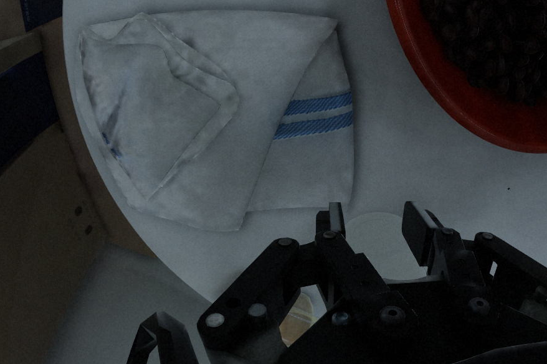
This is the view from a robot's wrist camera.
fingertip distance (the white towel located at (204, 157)):
13 cm
L/R offset from the jaws to point (128, 198):
22 cm to the left
point (303, 59) horizontal offset from tool tip:
4 cm to the left
